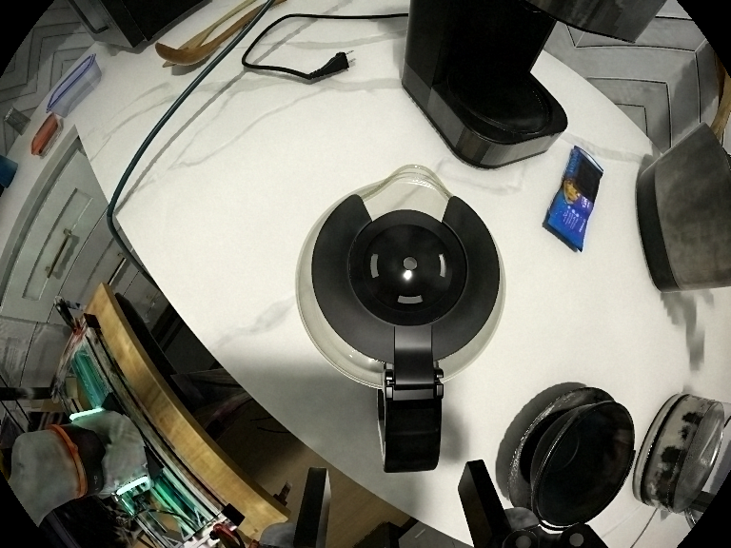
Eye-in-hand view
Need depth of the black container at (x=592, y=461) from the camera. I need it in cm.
16.6
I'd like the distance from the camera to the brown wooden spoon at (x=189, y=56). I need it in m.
0.275
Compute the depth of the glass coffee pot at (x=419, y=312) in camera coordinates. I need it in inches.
5.1
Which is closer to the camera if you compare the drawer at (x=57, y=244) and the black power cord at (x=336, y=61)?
black power cord
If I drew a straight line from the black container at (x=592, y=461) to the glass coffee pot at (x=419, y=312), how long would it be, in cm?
25.0
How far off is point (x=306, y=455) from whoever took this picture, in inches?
39.7
